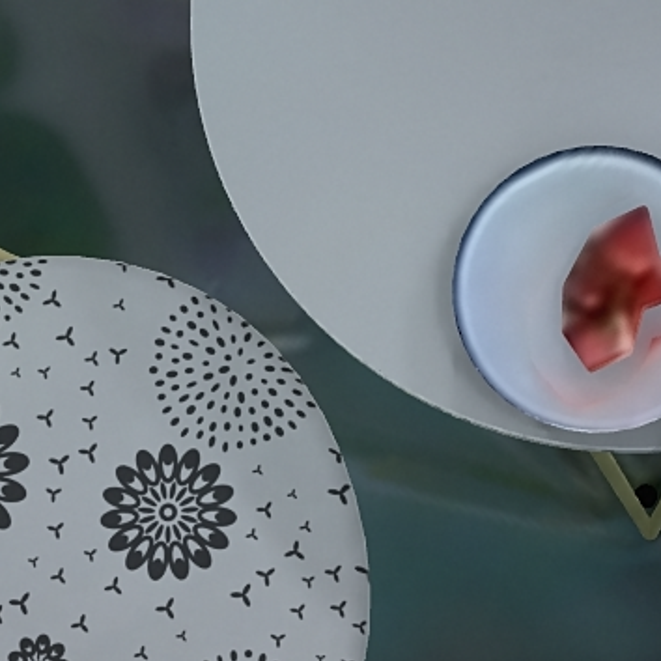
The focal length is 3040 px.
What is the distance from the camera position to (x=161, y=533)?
189.8 cm

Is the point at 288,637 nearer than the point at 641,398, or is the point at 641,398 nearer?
the point at 641,398

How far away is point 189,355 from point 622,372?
346 mm

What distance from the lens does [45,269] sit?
1.941 m

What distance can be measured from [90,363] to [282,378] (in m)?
0.122

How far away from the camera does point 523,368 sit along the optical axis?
168.1cm

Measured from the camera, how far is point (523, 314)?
1690mm

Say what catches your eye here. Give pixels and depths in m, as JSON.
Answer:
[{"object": "red chunk", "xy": [615, 288], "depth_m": 1.660}]

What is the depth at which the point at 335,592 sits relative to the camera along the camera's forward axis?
1889mm

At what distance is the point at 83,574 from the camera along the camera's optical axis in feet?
6.231

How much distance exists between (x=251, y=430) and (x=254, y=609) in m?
0.112

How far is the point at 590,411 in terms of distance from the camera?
1.668 meters

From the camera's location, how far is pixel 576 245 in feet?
5.550

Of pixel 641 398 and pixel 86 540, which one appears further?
pixel 86 540

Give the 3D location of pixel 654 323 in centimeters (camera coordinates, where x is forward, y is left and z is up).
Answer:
(168.0, -17.9, 0.4)

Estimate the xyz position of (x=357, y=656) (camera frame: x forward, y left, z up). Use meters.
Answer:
(1.889, -0.017, -0.202)
